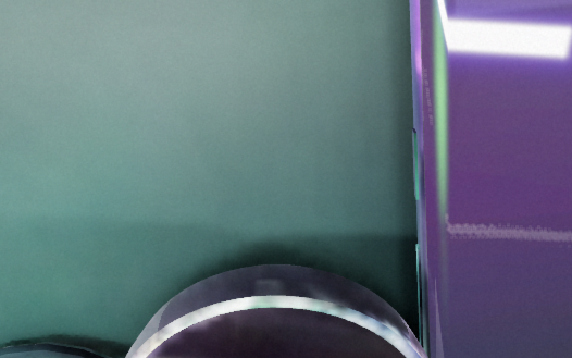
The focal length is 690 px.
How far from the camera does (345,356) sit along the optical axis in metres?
0.10

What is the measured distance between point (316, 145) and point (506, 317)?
0.133ft

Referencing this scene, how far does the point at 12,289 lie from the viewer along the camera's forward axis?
0.394 feet

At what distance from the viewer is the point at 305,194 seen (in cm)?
11.2

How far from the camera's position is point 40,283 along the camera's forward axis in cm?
11.9

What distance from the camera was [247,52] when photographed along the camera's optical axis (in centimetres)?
10.2

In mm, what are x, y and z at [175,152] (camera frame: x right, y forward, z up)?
(-17, 109, 4)

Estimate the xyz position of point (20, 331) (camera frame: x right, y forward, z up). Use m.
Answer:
(-0.048, 0.124, -0.028)

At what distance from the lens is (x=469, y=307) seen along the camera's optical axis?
0.356ft

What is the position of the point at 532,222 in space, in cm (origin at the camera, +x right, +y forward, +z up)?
(3.6, 10.2, -0.6)

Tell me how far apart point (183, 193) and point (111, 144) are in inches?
0.54

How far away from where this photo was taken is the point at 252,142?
0.354 feet

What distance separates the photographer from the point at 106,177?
0.363ft

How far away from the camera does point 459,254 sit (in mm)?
104

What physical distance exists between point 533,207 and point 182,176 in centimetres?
5.4

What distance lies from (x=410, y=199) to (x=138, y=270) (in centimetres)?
4.8
